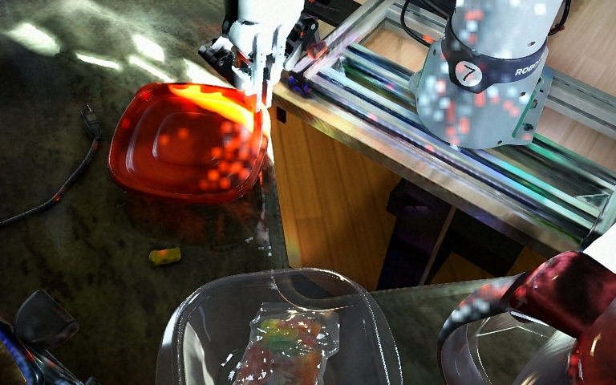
the red food storage lid located at column 174, row 131 camera depth (m): 0.594
nearer of the power cable located at column 95, row 133 and point column 430, row 18: power cable located at column 95, row 133
proximity winner point column 110, row 380 vs point column 520, row 83: point column 110, row 380
measured depth of point column 494, row 141 (m): 0.744
point column 147, row 319 depth (m): 0.516
point column 353, row 228 z distance from camera (m): 1.673
point column 334, row 227 camera depth (m): 1.674
